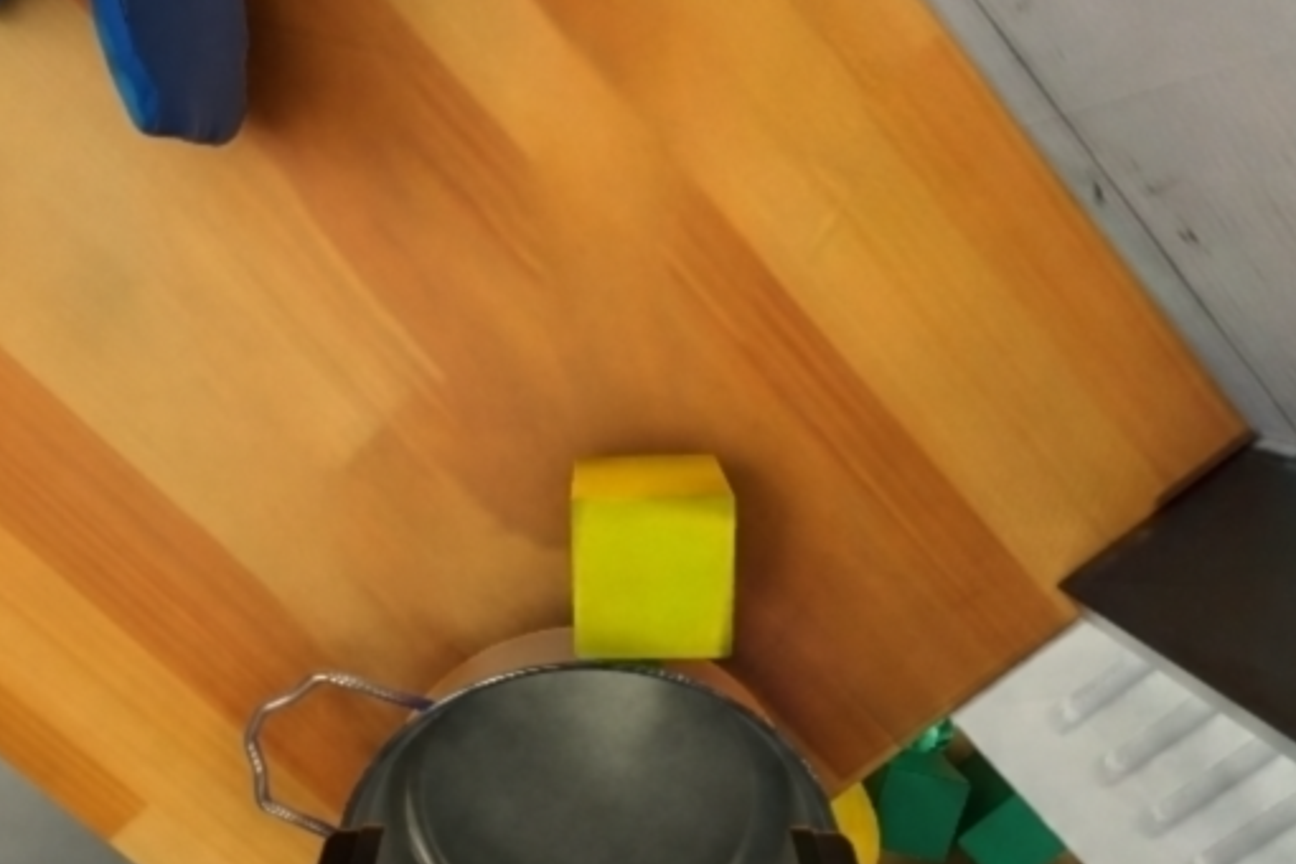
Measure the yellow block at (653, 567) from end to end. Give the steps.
Physical size ≈ 4.0 cm
Edge pixels: (653, 454), (653, 657)
Apparent size = 657 − 454 = 203 px
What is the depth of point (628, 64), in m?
0.158
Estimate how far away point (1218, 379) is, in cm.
17.1
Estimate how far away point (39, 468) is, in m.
0.181
